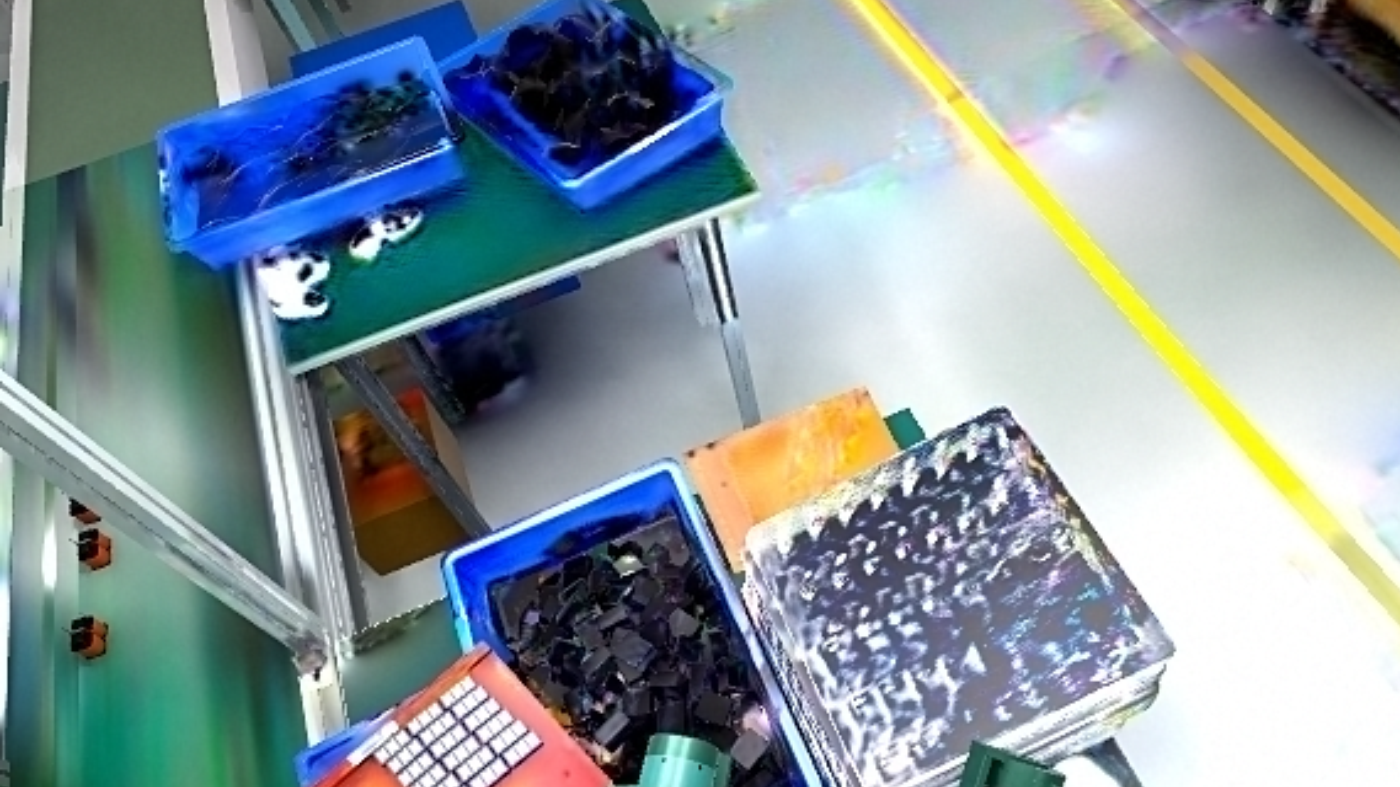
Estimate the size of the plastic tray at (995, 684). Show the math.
True size ~ 35.5 cm
Opposite edges: (807, 670), (1094, 526)
Size in the image = sqrt((1094 - 807)**2 + (670 - 526)**2) = 321 px
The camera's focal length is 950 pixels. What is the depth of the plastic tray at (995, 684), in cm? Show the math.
Depth = focal length * true size / size in the image = 950 * 35.5 / 321 = 105.1 cm
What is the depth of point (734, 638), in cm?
122.4
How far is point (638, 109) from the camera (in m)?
1.715
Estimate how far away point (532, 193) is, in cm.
177.9
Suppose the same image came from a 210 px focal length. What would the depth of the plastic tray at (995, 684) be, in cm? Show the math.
Depth = focal length * true size / size in the image = 210 * 35.5 / 321 = 23.2 cm
